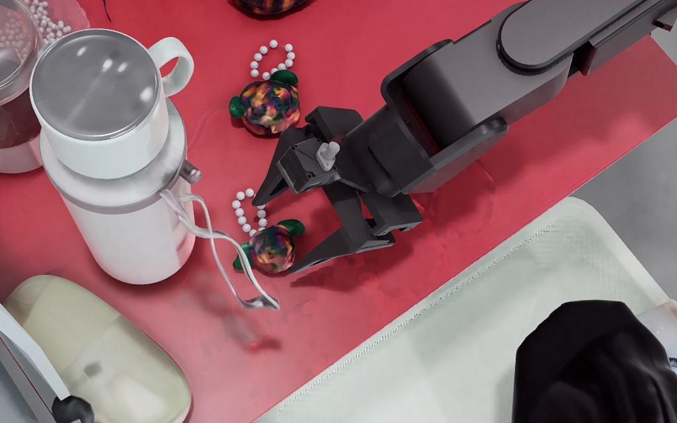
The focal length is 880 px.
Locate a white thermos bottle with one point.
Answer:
[139, 206]

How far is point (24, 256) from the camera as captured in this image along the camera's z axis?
688 mm

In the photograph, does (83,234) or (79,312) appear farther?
(79,312)

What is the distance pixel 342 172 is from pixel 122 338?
0.211 metres

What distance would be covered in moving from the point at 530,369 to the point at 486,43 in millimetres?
494

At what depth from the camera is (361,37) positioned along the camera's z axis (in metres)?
0.789

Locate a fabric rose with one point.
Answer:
[261, 107]

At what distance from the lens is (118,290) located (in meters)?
0.689

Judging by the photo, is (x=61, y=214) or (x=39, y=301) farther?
(x=61, y=214)

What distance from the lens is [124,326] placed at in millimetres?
653

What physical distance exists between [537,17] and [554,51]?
25mm

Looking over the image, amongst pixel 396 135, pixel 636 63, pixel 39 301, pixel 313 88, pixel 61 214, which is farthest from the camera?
pixel 636 63

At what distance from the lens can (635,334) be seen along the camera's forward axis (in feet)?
3.246

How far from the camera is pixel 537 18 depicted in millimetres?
564

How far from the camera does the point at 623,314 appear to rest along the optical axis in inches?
39.15

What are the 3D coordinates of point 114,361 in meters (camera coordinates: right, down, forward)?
(-0.164, 0.110, 0.642)

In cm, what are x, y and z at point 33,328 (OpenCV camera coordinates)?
(-22.4, 8.5, 64.3)

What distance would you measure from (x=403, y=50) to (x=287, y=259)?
0.230m

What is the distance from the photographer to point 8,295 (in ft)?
2.219
